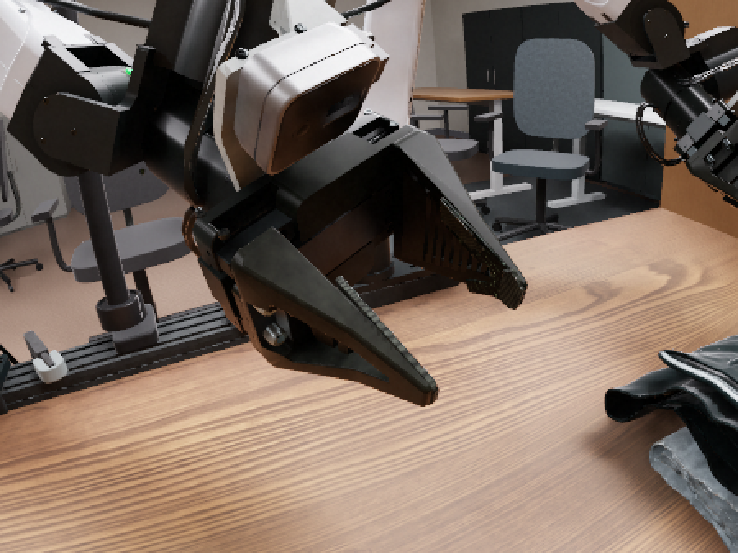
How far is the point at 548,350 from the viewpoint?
0.45 metres

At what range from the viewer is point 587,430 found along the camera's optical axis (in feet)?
1.13

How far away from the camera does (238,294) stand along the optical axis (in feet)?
0.62

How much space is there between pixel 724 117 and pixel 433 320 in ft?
1.11

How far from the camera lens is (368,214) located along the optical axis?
225mm

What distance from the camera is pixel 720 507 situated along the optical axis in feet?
0.78

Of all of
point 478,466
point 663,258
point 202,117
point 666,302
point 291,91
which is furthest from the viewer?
point 663,258

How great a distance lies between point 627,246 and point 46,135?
68.6cm

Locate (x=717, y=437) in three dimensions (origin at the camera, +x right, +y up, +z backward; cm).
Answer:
(21.2, -9.2, -25.6)

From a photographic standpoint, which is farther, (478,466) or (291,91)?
(478,466)

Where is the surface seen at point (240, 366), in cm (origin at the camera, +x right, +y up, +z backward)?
(-11.9, -8.2, -46.5)

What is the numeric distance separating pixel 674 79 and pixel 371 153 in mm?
393

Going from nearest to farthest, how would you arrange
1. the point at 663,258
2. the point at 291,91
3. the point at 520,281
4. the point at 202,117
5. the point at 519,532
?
the point at 291,91, the point at 520,281, the point at 202,117, the point at 519,532, the point at 663,258

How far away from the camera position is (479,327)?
497 millimetres

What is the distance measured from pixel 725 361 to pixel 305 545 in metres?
0.29

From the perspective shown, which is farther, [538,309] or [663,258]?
[663,258]

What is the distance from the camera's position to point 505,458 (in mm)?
329

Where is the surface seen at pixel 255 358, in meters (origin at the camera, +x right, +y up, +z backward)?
(-0.107, -0.076, -0.477)

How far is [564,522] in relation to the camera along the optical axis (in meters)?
0.27

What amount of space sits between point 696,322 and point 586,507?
0.969 feet

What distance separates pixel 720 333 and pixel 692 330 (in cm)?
3.2

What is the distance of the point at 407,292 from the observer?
562 mm

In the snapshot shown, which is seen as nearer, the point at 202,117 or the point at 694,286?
the point at 202,117
